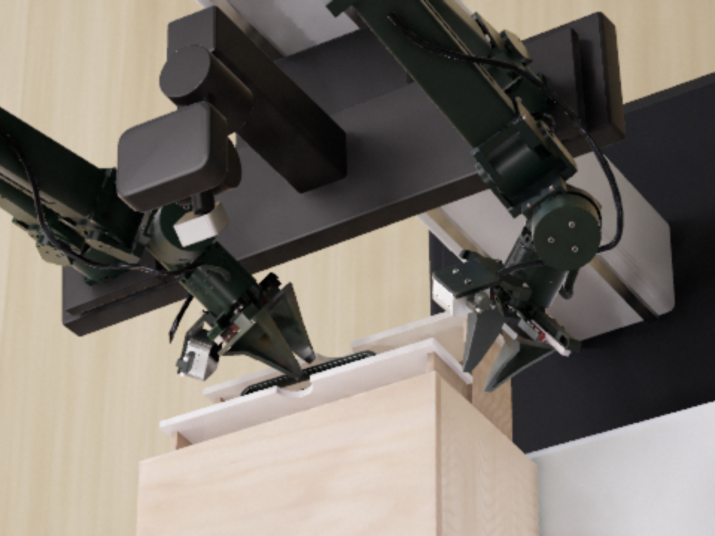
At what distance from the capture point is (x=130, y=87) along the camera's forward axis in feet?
18.036

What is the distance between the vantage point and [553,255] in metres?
3.394

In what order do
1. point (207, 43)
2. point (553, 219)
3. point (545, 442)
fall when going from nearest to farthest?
point (553, 219), point (207, 43), point (545, 442)

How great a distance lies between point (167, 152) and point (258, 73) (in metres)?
0.221

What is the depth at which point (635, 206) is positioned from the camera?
439.4 centimetres

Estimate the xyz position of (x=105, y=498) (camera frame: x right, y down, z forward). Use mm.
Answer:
(-348, 317, 5113)

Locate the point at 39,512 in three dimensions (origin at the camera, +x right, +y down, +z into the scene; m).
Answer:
(-0.443, 0.341, 5.164)

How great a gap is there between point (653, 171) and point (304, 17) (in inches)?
29.25

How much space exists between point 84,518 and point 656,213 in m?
1.074

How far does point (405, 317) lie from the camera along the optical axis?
16.354ft

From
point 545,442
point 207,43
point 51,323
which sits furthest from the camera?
point 51,323

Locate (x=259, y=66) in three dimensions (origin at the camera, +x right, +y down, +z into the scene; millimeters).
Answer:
(-98, -203, 3737)

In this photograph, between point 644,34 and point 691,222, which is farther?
point 644,34

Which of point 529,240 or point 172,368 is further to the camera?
point 172,368

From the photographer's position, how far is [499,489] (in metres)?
3.665

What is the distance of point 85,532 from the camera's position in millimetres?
5100

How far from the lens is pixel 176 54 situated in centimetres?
367.1

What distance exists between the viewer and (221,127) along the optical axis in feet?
11.640

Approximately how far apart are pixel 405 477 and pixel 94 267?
1.362 feet

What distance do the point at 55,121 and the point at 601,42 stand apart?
6.358ft

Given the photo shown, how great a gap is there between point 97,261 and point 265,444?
0.333m

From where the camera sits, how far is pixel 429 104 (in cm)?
382.5
